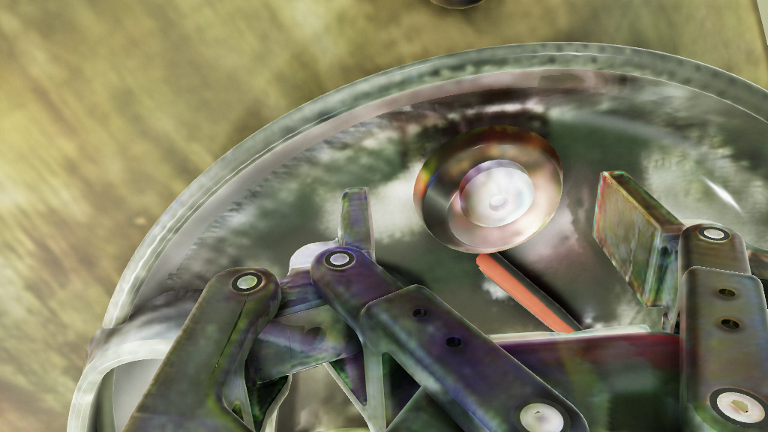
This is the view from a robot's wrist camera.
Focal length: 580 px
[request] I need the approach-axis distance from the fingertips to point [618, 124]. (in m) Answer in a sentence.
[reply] Along the gripper's pointing direction, point [618, 124] lies ahead of the fingertips by 0.016 m.
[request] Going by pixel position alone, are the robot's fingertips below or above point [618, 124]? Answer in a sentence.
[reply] In the photo, the robot's fingertips are below point [618, 124].
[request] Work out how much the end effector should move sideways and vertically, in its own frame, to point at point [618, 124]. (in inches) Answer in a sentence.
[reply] To line the gripper up with point [618, 124] in its own frame, it should move 1.8 in to the right and 0.7 in up.
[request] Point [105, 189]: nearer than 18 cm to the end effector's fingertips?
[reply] yes
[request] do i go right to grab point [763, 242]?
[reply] yes
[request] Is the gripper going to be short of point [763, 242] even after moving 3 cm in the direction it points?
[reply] no
